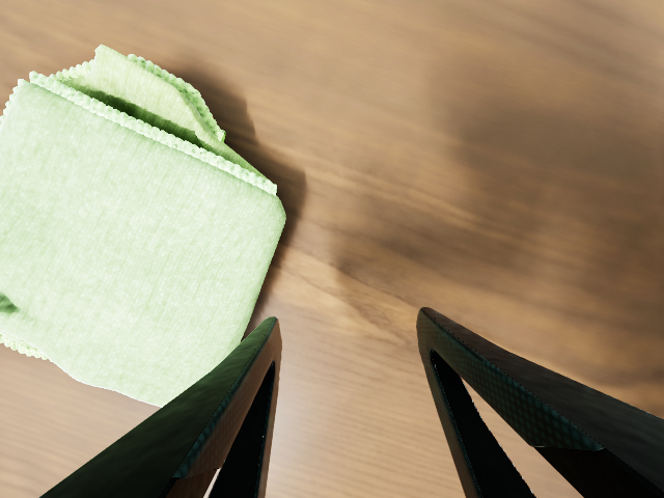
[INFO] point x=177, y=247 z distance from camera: 11.2 cm
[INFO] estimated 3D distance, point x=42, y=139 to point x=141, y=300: 8.5 cm
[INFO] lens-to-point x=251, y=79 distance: 14.4 cm
